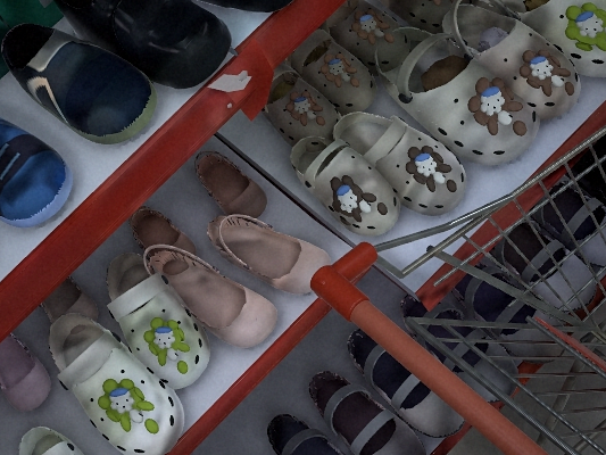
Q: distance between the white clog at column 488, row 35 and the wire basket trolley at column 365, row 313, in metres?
I'd say 0.43 m.
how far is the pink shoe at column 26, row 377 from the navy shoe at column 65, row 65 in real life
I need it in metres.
That's roughly 0.46 m.
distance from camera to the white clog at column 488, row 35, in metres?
I'd say 1.27 m.
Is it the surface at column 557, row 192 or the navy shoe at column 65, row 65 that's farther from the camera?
The surface at column 557, row 192 lies farther out.
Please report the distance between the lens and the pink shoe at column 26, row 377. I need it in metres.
It's 1.30 m away.
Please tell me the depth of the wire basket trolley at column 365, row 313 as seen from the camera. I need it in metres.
The camera is 1.00 m from the wire basket trolley at column 365, row 313.
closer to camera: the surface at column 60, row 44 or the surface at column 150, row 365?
The surface at column 60, row 44 is closer.
